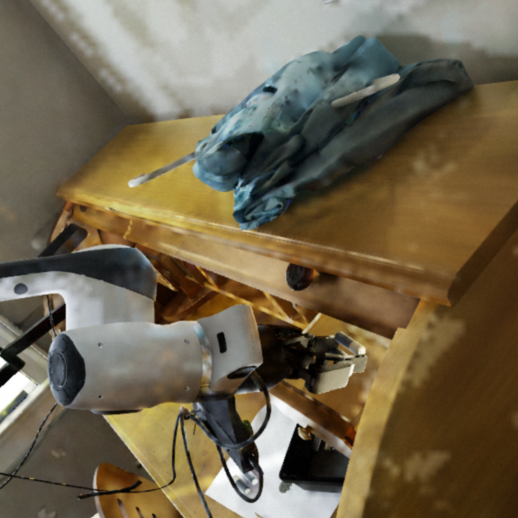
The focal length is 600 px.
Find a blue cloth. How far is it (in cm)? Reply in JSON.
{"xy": [281, 147], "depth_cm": 59.9}
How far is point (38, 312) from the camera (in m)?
1.59
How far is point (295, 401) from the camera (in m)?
0.73
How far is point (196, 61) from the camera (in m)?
1.07
